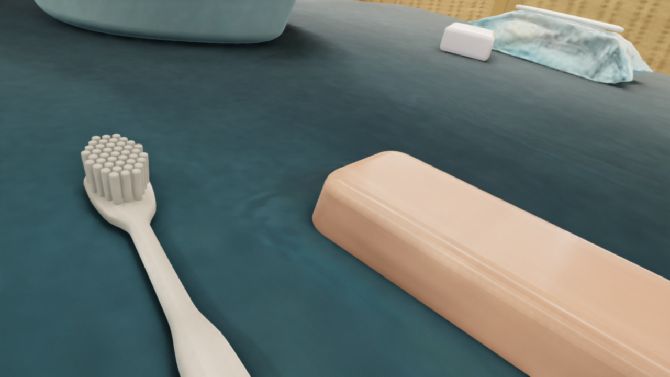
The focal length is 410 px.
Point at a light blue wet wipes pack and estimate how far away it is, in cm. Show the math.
Location: (533, 31)
Edges: (468, 22), (644, 62)
Size in the image = √((644 - 468)² + (62 - 22)²) = 180 px
True size ≈ 20.5 cm
Depth = focal length · true size / size in the image = 410 · 20.5 / 180 = 46.7 cm
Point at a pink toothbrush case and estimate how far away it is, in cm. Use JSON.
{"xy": [604, 330], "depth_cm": 8.1}
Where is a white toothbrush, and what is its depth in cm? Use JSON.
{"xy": [196, 344], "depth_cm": 7.1}
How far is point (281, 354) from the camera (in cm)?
8.2
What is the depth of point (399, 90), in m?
0.270
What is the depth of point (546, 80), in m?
0.396
